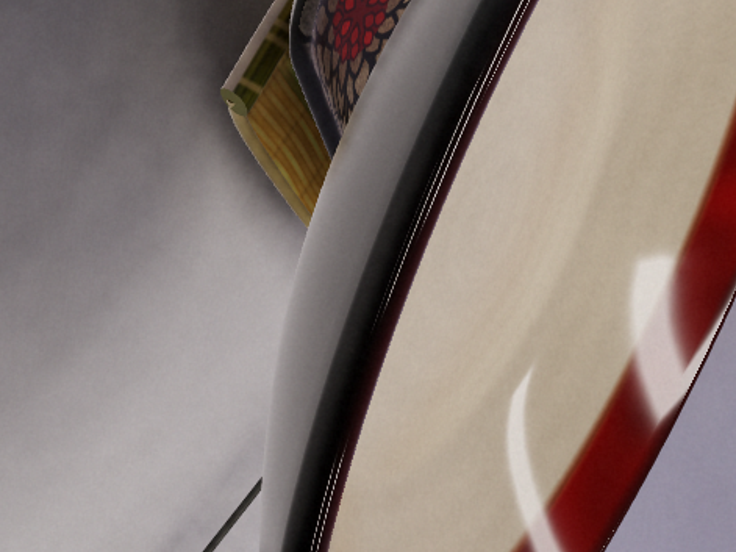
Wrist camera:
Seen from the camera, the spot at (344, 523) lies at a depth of 7.3 inches.
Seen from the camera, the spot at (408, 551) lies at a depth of 8.3 inches.
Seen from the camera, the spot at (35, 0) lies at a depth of 10.3 inches.
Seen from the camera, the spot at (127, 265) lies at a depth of 13.3 inches.
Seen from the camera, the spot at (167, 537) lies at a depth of 17.2 inches.
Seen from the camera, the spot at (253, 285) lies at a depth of 16.0 inches.
